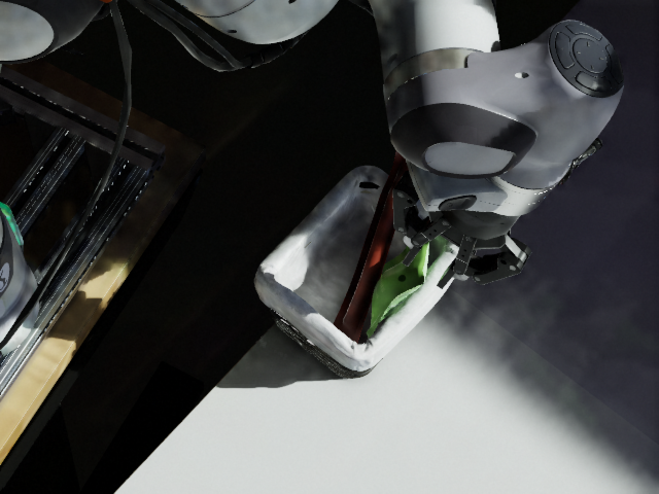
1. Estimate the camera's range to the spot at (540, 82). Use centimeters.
117 centimetres.
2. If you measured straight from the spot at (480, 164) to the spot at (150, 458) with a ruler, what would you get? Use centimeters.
52 centimetres.
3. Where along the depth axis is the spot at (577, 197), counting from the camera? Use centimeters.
171 centimetres.
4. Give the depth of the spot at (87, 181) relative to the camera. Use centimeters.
168 centimetres.
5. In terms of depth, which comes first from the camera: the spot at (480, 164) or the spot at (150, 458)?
The spot at (480, 164).
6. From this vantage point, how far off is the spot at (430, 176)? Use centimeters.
128 centimetres.
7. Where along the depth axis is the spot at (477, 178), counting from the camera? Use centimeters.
123 centimetres.
